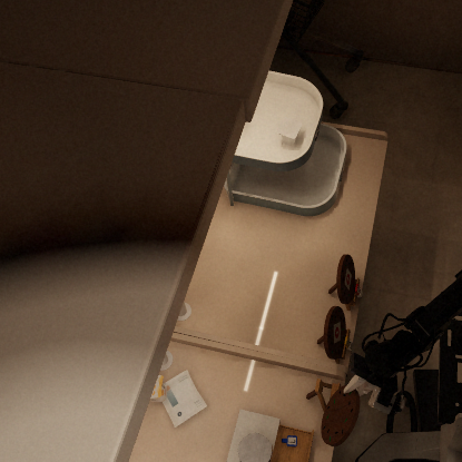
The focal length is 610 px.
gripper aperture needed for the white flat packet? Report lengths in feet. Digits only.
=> 0.3
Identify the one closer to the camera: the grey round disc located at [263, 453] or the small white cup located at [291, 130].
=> grey round disc
